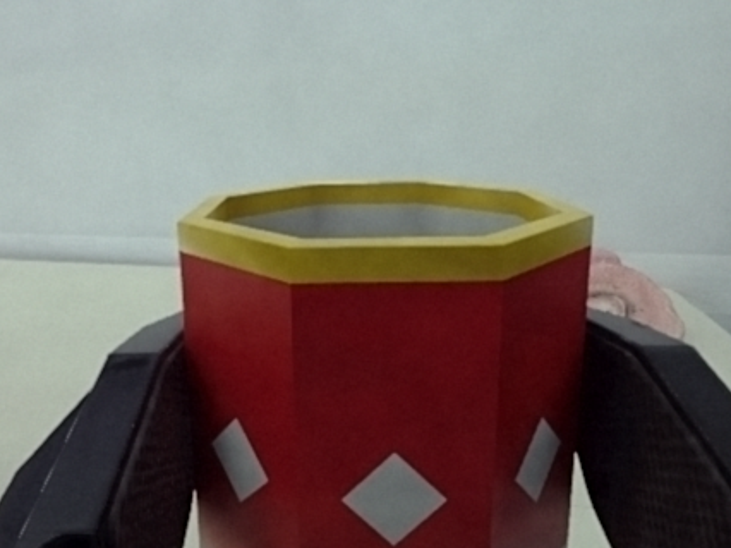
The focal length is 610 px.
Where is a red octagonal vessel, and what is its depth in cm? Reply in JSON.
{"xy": [323, 346], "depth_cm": 6.6}
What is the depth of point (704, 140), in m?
0.635
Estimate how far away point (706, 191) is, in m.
0.646
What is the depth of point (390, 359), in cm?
6.6
